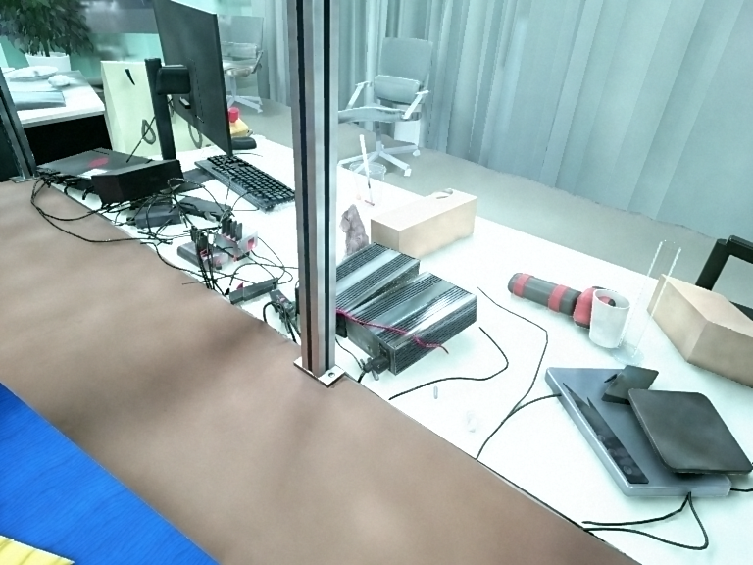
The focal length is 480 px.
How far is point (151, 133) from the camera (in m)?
1.57
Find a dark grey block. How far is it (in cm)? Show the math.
Location: (255, 290)
Opposite edges: (229, 299), (278, 283)
Size in pixels = √((278 - 229)² + (299 - 283)²) = 52 px
Real size ≈ 10.6 cm
Distance = focal length · real size / size in pixels = 480 · 10.6 / 52 = 97.8 cm
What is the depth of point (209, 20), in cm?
106.5
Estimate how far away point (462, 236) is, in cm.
120.7
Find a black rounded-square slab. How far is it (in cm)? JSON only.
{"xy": [672, 428], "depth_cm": 67.7}
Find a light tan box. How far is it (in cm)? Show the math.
Location: (432, 220)
Opposite edges: (416, 201), (436, 250)
Size in pixels = √((436 - 416)² + (250 - 201)²) = 53 px
Real size ≈ 12.8 cm
Distance = focal length · real size / size in pixels = 480 · 12.8 / 53 = 115.9 cm
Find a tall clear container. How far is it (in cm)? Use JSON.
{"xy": [664, 251], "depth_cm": 73.9}
